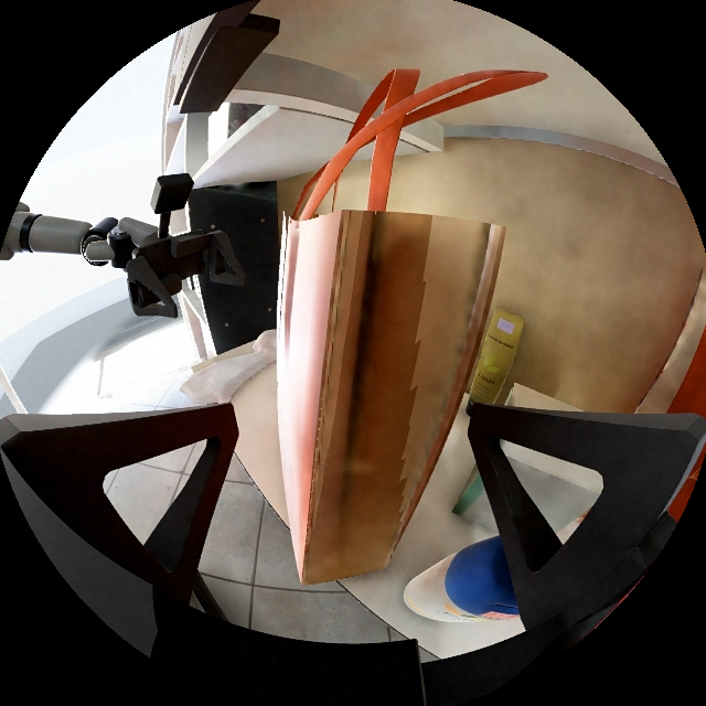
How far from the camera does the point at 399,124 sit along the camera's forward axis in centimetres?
6.6

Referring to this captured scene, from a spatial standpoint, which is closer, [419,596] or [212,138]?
[419,596]

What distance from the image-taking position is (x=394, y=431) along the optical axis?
68 mm

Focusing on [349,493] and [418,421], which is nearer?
[418,421]

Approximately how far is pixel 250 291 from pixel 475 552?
2.024ft

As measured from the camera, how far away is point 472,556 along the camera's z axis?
6.9 cm

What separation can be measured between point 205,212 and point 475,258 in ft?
1.833

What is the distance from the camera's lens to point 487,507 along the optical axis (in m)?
0.162

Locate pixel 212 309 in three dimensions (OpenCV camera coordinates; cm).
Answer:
(-32.0, -9.9, 50.8)

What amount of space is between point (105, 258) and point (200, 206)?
248 mm

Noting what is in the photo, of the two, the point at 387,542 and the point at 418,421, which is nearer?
the point at 418,421

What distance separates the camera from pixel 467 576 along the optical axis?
0.204ft

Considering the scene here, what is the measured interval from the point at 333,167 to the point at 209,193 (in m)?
0.510

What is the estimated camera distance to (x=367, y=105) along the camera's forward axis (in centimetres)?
10.0

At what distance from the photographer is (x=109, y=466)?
29mm

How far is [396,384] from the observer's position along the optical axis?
0.203 feet

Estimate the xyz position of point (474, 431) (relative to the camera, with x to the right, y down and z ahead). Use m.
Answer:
(0.045, 0.029, 0.082)
